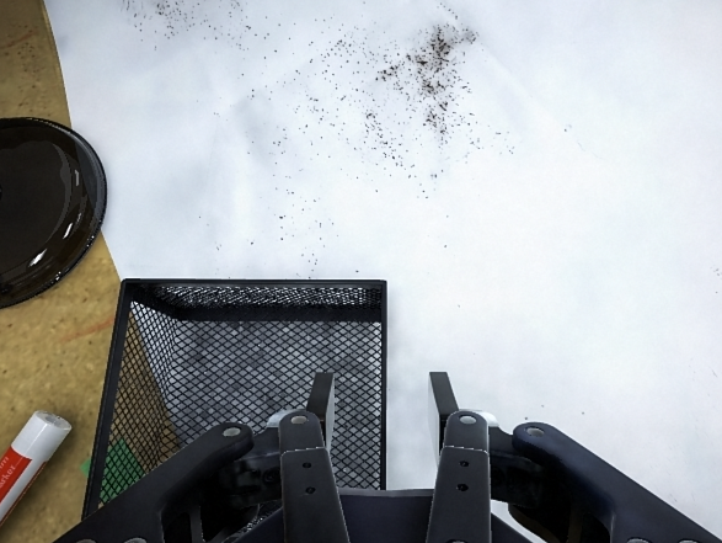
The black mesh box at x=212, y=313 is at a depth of 25.5 centimeters.
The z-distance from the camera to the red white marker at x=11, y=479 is 22.4 centimeters.
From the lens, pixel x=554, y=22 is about 31.6 centimeters away.
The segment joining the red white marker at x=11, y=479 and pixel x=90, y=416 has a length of 3.9 centimeters.
